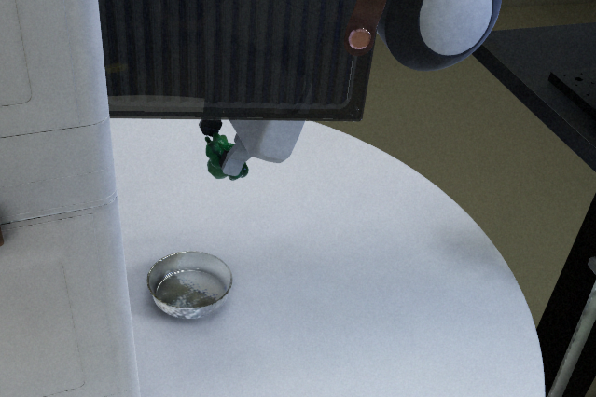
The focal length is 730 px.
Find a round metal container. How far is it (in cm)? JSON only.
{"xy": [180, 283], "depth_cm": 83.7}
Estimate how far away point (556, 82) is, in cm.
95.3
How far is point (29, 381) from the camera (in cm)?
58.5
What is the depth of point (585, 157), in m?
0.869
